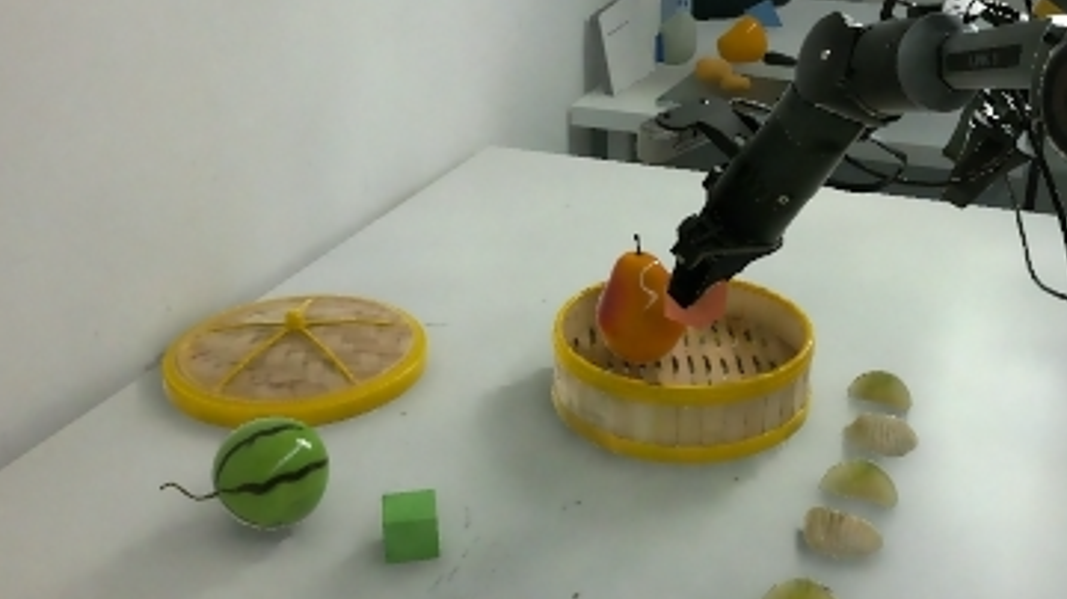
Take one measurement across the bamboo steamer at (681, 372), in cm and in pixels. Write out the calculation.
Real size ≈ 20.7 cm
Edges: (554, 372), (812, 372)
Size in the image = 812 − 554 = 258 px
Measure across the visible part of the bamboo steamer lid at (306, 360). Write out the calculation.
Real size ≈ 21.5 cm
Edges: (163, 365), (426, 356)
Size in the image = √((426 − 163)² + (365 − 356)²) = 263 px
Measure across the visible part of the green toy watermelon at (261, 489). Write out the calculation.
Real size ≈ 6.9 cm
Edges: (224, 441), (287, 524)
Size in the image = √((287 − 224)² + (524 − 441)²) = 104 px
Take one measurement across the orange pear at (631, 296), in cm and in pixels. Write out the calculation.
Real size ≈ 9.2 cm
Edges: (619, 258), (654, 361)
Size in the image = √((654 − 619)² + (361 − 258)²) = 109 px
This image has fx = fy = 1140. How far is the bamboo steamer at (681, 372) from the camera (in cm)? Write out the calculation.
Distance = focal length × real size ÷ size in the image = 1140 × 20.7 ÷ 258 = 91.5 cm
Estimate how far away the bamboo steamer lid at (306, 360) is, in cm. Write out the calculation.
Distance = focal length × real size ÷ size in the image = 1140 × 21.5 ÷ 263 = 93.2 cm
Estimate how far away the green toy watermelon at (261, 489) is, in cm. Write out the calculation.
Distance = focal length × real size ÷ size in the image = 1140 × 6.9 ÷ 104 = 75.6 cm
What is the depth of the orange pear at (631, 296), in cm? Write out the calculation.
Distance = focal length × real size ÷ size in the image = 1140 × 9.2 ÷ 109 = 96.2 cm
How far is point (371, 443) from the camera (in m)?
0.890
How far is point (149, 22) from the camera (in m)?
0.925
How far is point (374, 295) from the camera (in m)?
1.137
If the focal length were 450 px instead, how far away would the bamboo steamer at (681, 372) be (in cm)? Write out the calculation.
Distance = focal length × real size ÷ size in the image = 450 × 20.7 ÷ 258 = 36.1 cm
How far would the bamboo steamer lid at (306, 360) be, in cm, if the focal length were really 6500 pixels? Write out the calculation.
Distance = focal length × real size ÷ size in the image = 6500 × 21.5 ÷ 263 = 531.4 cm
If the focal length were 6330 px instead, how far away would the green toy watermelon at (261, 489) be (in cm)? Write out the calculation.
Distance = focal length × real size ÷ size in the image = 6330 × 6.9 ÷ 104 = 420.0 cm
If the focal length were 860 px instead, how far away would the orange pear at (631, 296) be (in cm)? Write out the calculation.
Distance = focal length × real size ÷ size in the image = 860 × 9.2 ÷ 109 = 72.6 cm
